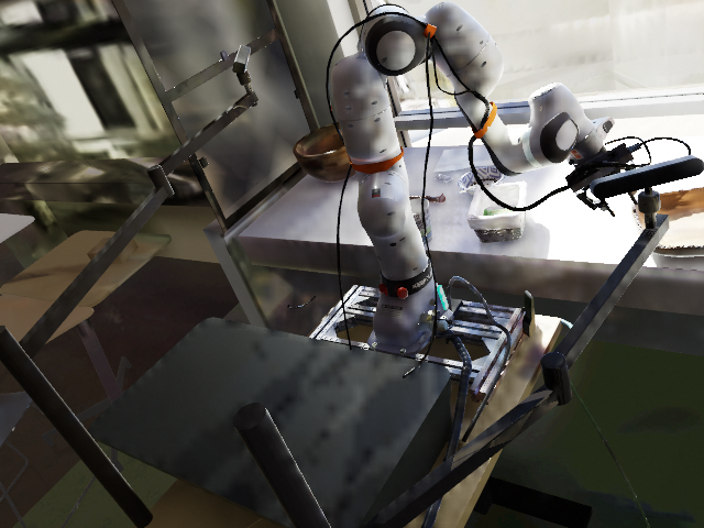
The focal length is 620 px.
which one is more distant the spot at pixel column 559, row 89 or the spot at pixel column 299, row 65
spot at pixel column 299, row 65
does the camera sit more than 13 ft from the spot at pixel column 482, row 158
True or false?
False
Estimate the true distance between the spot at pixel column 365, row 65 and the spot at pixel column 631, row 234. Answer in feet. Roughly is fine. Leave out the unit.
3
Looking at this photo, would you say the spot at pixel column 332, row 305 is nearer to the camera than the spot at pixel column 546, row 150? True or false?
False
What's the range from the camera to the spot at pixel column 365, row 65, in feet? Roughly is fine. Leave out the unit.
4
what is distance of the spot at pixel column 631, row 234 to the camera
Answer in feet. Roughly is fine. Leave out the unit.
5
